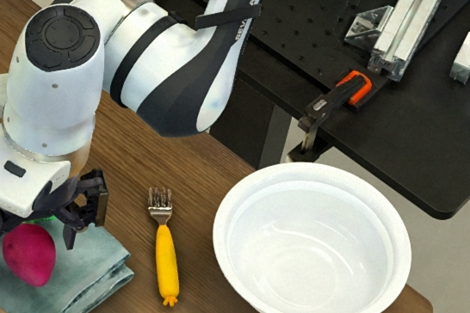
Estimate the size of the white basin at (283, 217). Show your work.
Physical size ≈ 20.9 cm
Opposite edges: (244, 178), (379, 312)
Apparent size = √((379 - 244)² + (312 - 178)²) = 190 px
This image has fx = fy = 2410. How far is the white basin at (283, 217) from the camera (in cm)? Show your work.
Depth = focal length · physical size / apparent size = 2410 · 20.9 / 190 = 265.1 cm
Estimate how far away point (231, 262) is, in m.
2.50
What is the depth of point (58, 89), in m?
2.20
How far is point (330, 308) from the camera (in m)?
2.55
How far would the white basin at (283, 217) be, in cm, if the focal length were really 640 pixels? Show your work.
Depth = focal length · physical size / apparent size = 640 · 20.9 / 190 = 70.4 cm
